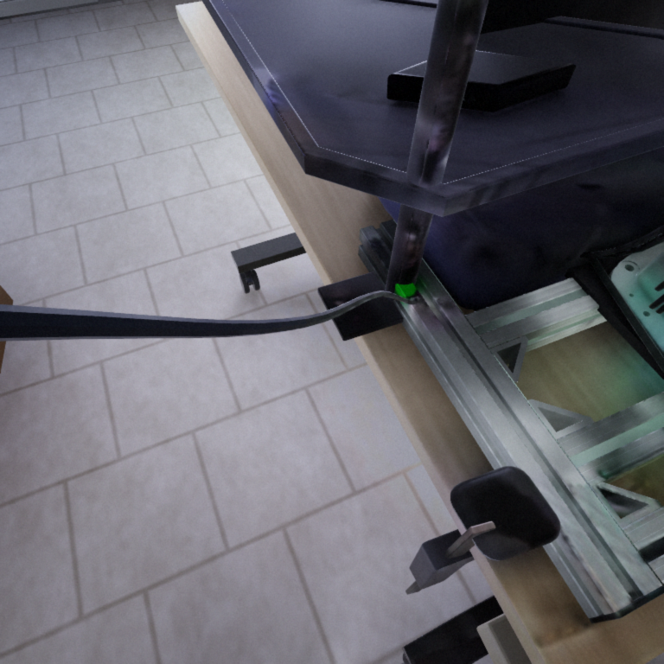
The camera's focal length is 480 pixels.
Input: Guess how far the flat black slab at pixel (510, 86) is from the lens. No need to be exact.
Output: ~16 inches
Input: Pixel (590, 188) is how far from the camera? No need to be exact.
Output: ~19 inches
Input: What's the straight distance from the flat black slab at pixel (510, 86) over to pixel (566, 234)? No need to be exact.
Output: ~6 inches
Input: Which sits closer to the camera, pixel (447, 534) or pixel (453, 86), in this frame?
Output: pixel (453, 86)
Input: the camera and pixel (656, 173) more than 10 inches apart? Write 1 for yes and 0 for no.
Output: 1
